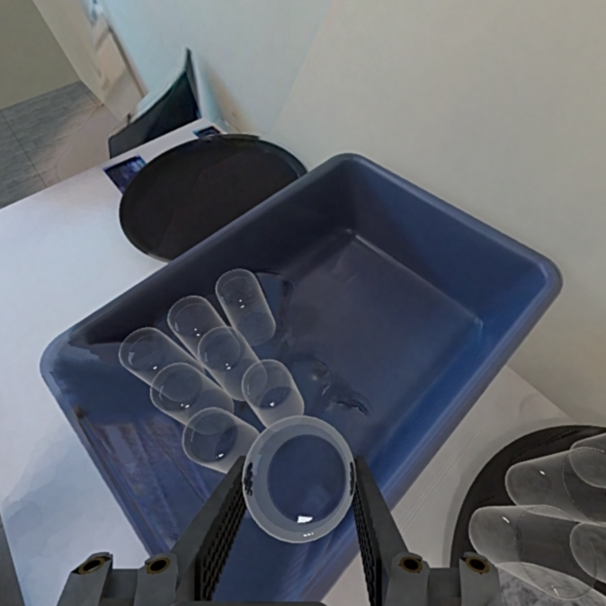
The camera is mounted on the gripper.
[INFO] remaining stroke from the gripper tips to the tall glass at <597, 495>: 14.9 centimetres.
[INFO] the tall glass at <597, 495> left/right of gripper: Right.
